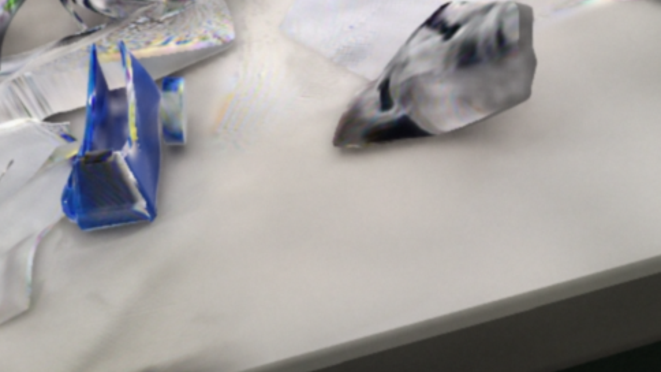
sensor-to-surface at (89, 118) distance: 79.7 centimetres.
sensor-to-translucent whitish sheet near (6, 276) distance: 73.4 centimetres.
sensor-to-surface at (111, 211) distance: 76.3 centimetres.
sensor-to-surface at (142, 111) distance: 83.4 centimetres.
